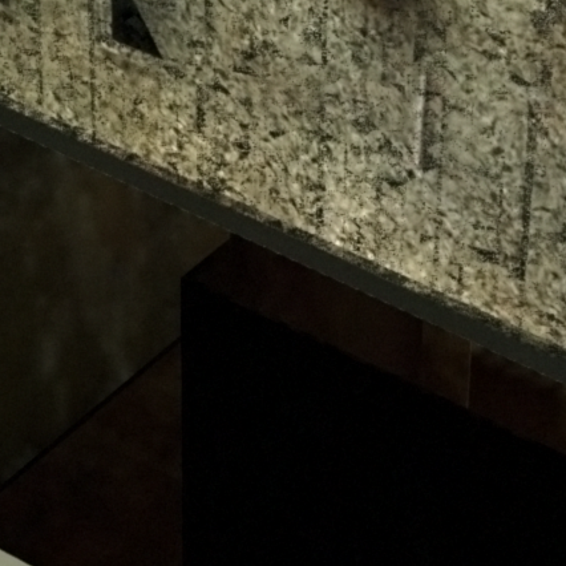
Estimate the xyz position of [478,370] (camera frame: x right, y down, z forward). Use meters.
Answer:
(0.298, 0.132, 5.374)

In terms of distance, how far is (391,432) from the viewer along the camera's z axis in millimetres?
4650

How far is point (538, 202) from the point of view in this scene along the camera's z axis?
429.2 cm

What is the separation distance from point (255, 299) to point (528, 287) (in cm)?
63.7

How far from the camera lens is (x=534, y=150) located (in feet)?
13.945

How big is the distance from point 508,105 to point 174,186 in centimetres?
59.7

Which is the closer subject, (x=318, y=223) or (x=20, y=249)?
(x=318, y=223)

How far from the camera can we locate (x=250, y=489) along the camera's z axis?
489.4 centimetres

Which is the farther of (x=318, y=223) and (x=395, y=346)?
(x=395, y=346)

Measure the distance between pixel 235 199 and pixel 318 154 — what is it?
0.607 feet

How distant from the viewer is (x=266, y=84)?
14.699 feet

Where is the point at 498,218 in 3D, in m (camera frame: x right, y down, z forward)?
(0.266, -0.079, 4.348)

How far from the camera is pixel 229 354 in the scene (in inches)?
187.84

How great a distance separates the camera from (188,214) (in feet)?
18.458

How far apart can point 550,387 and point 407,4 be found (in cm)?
117.9

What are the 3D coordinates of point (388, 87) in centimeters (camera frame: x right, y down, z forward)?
(13.0, -24.1, 434.7)

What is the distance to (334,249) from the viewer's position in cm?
455.0

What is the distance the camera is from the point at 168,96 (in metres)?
4.608

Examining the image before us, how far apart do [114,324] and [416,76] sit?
53.88 inches

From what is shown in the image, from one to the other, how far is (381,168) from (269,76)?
0.183 meters
